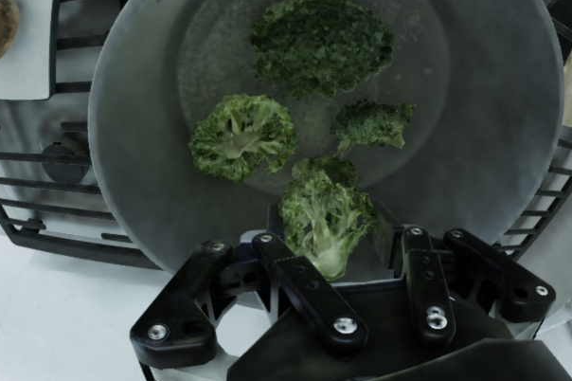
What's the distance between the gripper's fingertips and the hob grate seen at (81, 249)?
12 in
